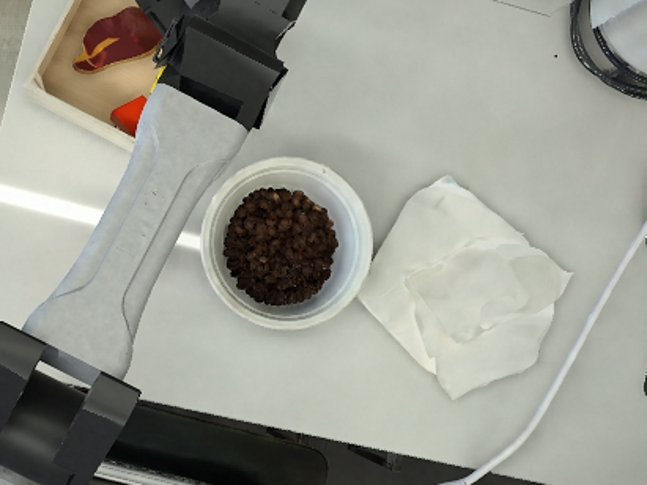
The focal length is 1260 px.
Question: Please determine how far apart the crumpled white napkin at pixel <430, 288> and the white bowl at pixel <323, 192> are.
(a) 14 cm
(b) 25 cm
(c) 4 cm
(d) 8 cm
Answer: a

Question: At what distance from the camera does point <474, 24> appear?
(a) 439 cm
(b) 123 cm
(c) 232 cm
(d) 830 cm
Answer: b

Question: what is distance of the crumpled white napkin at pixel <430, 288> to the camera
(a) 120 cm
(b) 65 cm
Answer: a

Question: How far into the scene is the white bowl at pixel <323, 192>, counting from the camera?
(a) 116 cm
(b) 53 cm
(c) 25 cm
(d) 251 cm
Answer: a

